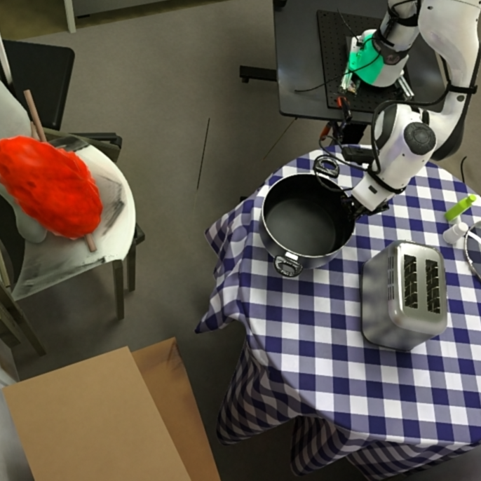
When the silver toaster at (414, 282) and the black pot at (316, 213) are compared by camera distance, the farther is the black pot.
As far as I can tell, the white container at (449, 235) is 1.43 meters from the camera.
The green bottle at (463, 202) appears at a camera distance of 1.41 meters.
The direct distance between the black pot at (316, 213) and the white container at (449, 235) works out to 0.42 meters.
